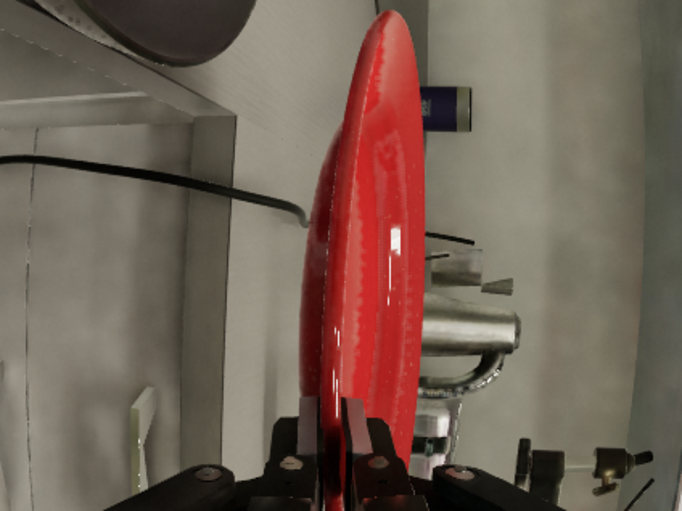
### Say the depth of pixel (x=369, y=510). (Unit: m) No need to be exact.
0.12 m

### At what distance from the camera does the silver container at (x=468, y=318) appear, in m? No need to be exact.
0.89 m

### Okay, pixel (x=317, y=61) versus pixel (x=275, y=473): which one's closer to the camera?
pixel (x=275, y=473)

### Estimate the real-world distance between pixel (x=238, y=478) and the silver container at (x=468, y=318). (Unit: m) No need to be exact.
0.44 m

### Any idea how far pixel (x=296, y=140) is from pixel (x=317, y=61), in m? No need to be exact.
0.13 m

### closer to camera: pixel (x=296, y=140) or pixel (x=238, y=478)?
pixel (x=238, y=478)

